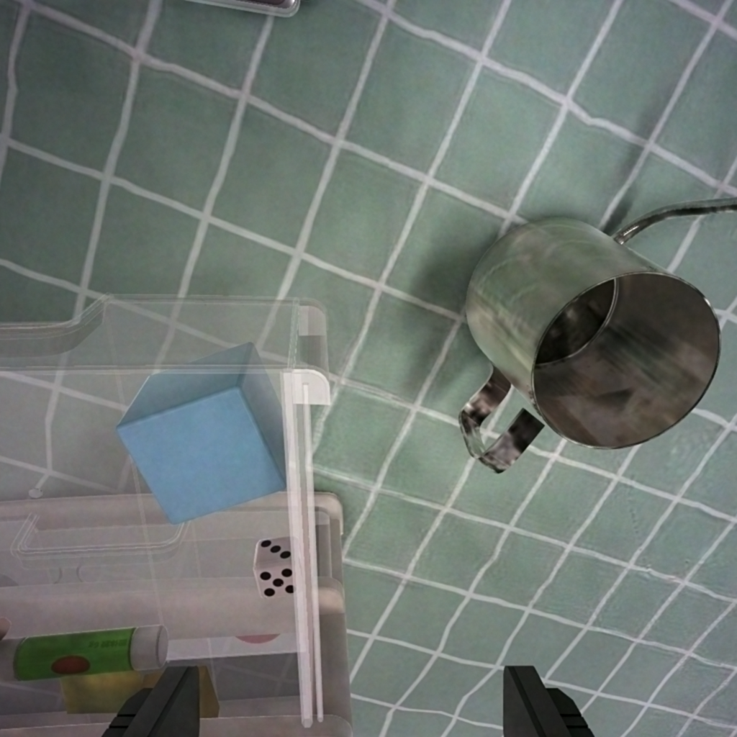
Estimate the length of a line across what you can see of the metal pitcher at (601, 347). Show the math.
Actual size ≈ 8.6 cm
Endpoints: (587, 223), (614, 448)
Size in pixels = sqrt((614 - 587)^2 + (448 - 223)^2) = 227 px
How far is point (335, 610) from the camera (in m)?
0.240
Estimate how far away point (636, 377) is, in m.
0.235
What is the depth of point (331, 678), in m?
0.214
